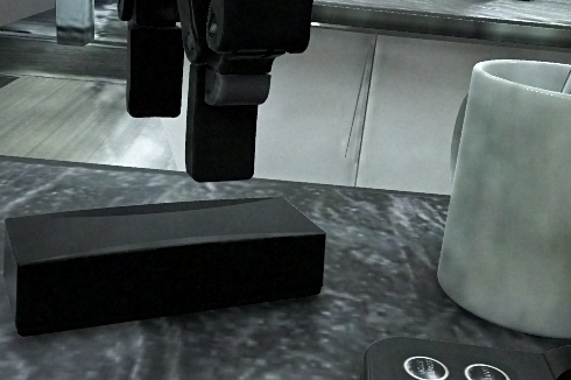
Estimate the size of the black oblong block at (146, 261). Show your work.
True size ≈ 12.1 cm
Opposite edges: (3, 278), (324, 242)
Size in pixels = √((324 − 3)² + (278 − 242)²) = 323 px
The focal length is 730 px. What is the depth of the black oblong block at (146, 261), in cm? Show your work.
Depth = focal length × true size / size in pixels = 730 × 12.1 / 323 = 27.3 cm
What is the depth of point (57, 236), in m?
0.268
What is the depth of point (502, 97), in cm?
27.1
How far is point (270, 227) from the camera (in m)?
0.294
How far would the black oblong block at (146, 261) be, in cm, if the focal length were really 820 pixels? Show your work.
Depth = focal length × true size / size in pixels = 820 × 12.1 / 323 = 30.7 cm
